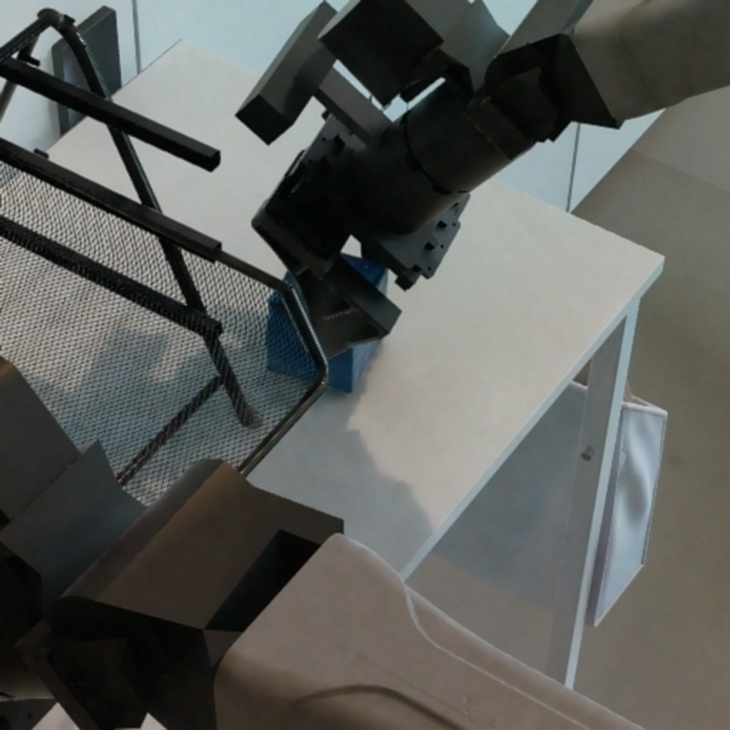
* **the black mesh rack seen at 148,297 distance from viewpoint (centimetres):** 114.7
* **the surface at 542,428 distance from viewpoint (centimetres):** 150.8
* **the surface at 147,203 distance from viewpoint (centimetres):** 114.0
* **the surface at 441,462 distance from viewpoint (centimetres):** 121.0
* **the surface at 362,632 distance from viewpoint (centimetres):** 58.6
